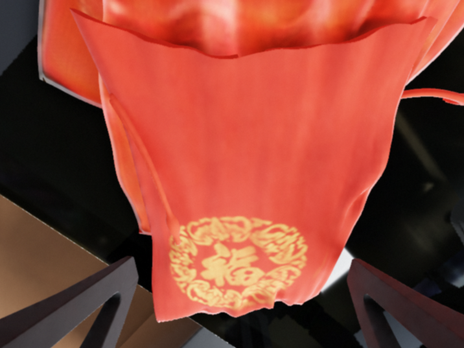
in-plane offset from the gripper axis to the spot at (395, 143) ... 3.1 inches right, then 1.9 inches up
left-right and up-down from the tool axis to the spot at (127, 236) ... 2.3 inches left, then 0.3 inches up
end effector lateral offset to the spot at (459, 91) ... 4.3 inches right
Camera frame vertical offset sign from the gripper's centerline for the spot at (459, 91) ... up
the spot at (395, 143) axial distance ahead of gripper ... 1.5 inches
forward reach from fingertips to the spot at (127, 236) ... 0.6 inches
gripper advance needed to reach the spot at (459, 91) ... 1.8 inches
